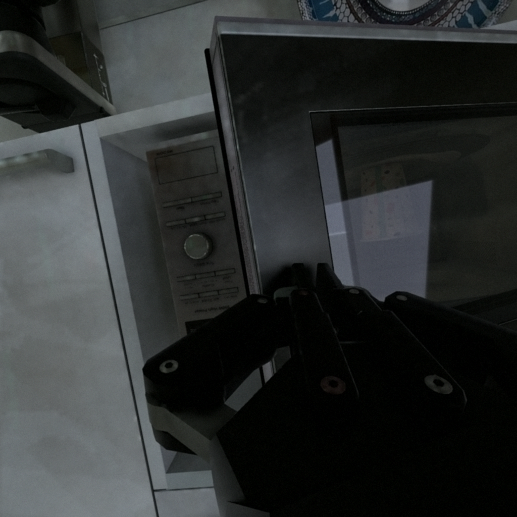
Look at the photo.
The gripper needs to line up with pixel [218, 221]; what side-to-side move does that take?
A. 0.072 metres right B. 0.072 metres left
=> B
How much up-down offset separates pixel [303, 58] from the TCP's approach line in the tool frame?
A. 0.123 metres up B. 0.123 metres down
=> A
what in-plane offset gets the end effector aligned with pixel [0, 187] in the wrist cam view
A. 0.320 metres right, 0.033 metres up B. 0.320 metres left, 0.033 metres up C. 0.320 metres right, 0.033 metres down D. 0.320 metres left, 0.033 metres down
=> B
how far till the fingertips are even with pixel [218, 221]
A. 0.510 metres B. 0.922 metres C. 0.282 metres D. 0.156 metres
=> D
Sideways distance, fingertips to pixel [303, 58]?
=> 0.003 metres left.
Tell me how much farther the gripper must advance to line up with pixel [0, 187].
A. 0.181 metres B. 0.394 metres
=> A
